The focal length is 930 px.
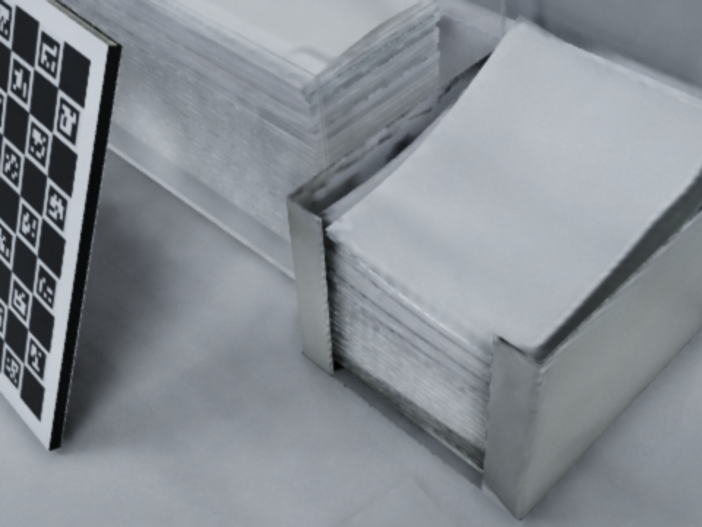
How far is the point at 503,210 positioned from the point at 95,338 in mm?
231

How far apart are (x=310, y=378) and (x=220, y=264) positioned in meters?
0.100

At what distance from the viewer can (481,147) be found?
1.429 ft

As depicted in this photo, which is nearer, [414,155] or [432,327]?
[432,327]

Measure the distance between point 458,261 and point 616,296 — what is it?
0.235 ft

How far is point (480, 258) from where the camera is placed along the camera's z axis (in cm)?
39.7

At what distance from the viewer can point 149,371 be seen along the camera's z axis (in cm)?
48.2

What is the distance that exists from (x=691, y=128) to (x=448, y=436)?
0.578ft

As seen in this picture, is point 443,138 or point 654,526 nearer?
point 654,526

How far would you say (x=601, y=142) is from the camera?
0.419 meters

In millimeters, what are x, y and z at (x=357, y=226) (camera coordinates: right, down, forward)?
(3, -16, 410)

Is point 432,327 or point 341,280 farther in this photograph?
point 341,280

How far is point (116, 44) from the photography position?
1.168 ft

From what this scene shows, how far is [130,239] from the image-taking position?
55.2 cm

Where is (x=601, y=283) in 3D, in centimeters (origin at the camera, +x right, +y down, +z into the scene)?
(10.1, 0.8, 37.4)

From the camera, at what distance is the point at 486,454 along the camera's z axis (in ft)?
1.302

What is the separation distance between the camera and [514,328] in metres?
0.368
